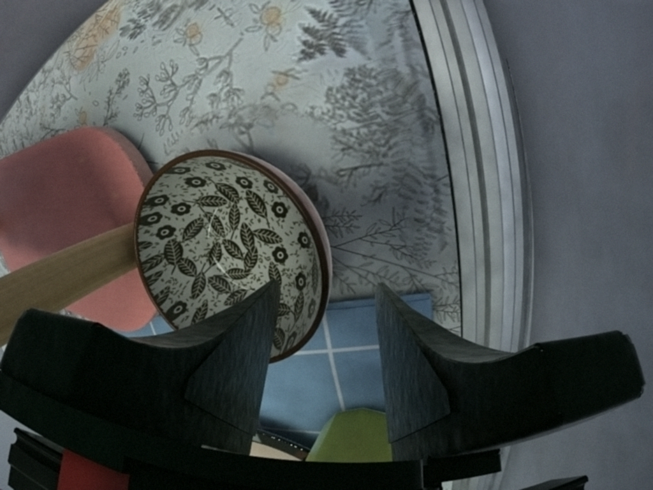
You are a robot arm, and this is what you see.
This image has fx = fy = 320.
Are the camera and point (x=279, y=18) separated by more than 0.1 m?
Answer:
yep
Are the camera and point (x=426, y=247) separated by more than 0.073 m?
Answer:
yep
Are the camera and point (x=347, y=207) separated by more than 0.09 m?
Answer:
yep
